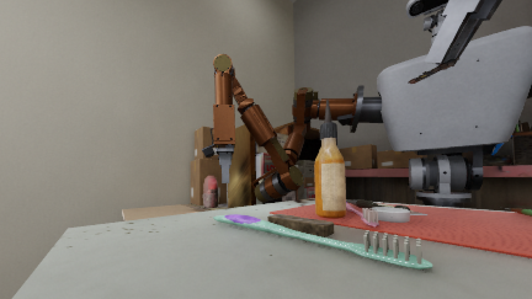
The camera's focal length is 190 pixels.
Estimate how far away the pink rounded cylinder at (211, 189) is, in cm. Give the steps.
Physical span ≈ 14.4 cm
Opposite edges: (211, 176), (211, 207)
Apparent span = 207 - 176 = 31 px
Depth = focal length · physical span / apparent span = 190 · 14.4 / 31 = 88.3 cm
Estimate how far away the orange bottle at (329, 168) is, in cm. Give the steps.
Physical span ≈ 10.4 cm
Opposite edges: (328, 123), (331, 219)
Apparent span = √((331 - 328)² + (219 - 123)²) = 96 px
Depth = focal length · physical span / apparent span = 190 · 10.4 / 96 = 20.6 cm
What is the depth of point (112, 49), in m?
0.846
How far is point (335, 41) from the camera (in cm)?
134.8
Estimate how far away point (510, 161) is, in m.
0.705
